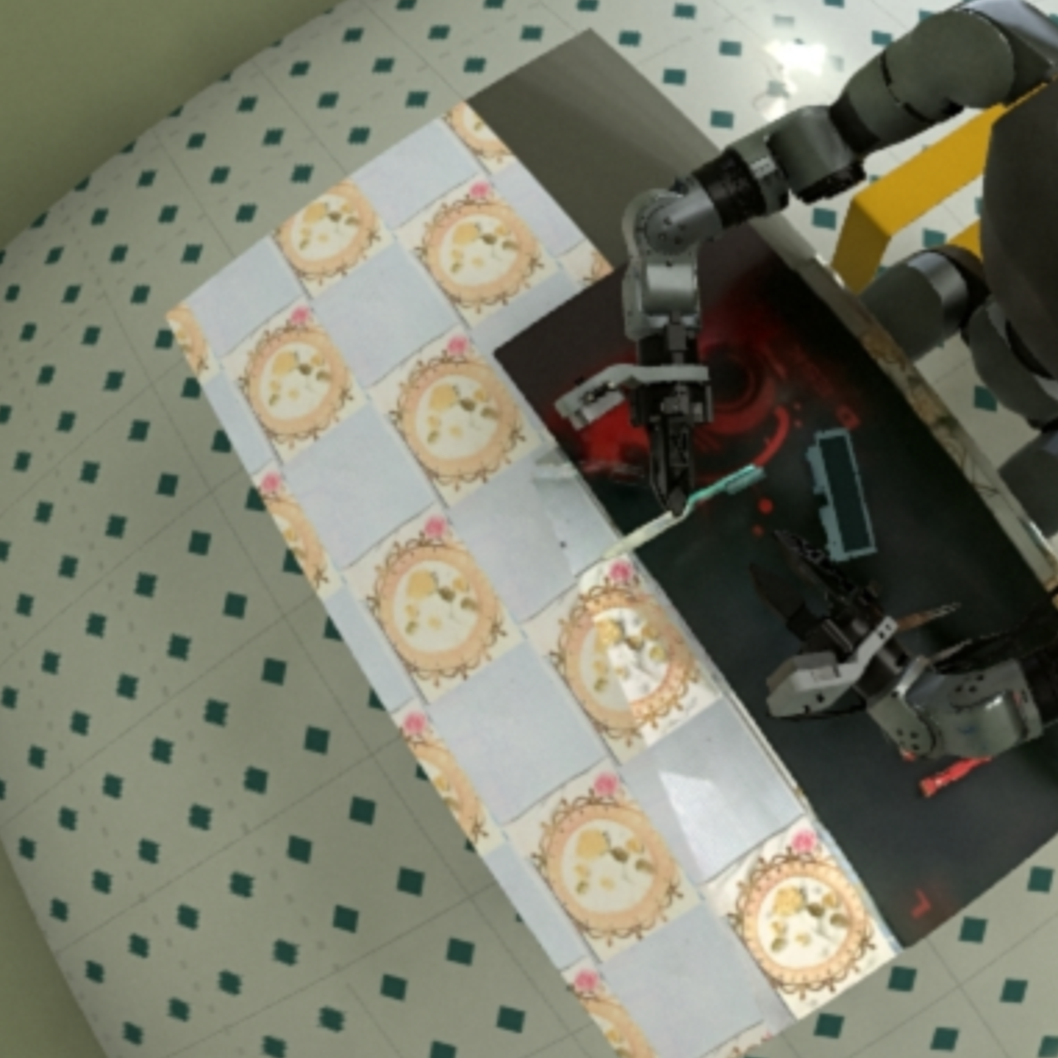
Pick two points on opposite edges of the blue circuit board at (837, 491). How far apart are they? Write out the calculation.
Physical size ≈ 12.0 cm
Endpoints: (824, 433), (853, 558)
Size in the image = √((853 - 824)² + (558 - 433)²) = 128 px
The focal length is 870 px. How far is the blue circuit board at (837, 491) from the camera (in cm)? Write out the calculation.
Depth = focal length · physical size / size in the image = 870 · 12.0 / 128 = 81.6 cm
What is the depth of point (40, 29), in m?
1.377
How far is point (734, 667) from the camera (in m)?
0.769
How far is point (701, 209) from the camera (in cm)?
60.4
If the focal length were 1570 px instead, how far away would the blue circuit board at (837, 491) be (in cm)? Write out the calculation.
Depth = focal length · physical size / size in the image = 1570 · 12.0 / 128 = 147.2 cm
